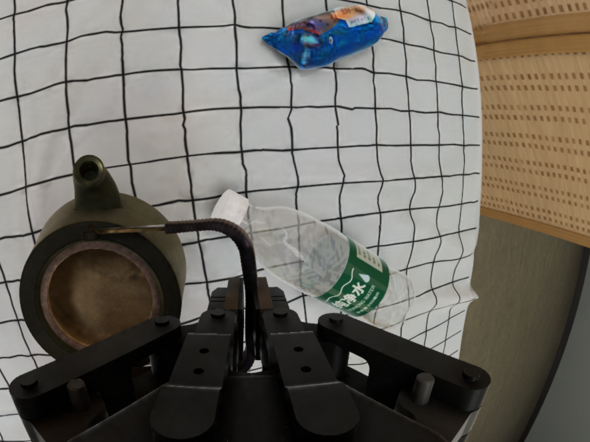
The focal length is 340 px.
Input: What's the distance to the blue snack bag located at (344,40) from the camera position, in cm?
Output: 26.4 cm
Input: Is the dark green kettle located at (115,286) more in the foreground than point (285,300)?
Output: No
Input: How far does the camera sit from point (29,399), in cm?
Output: 5.4 cm
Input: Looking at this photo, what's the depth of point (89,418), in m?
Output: 0.062 m
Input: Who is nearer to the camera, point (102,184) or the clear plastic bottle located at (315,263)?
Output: Point (102,184)
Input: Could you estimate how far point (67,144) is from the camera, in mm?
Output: 223 mm
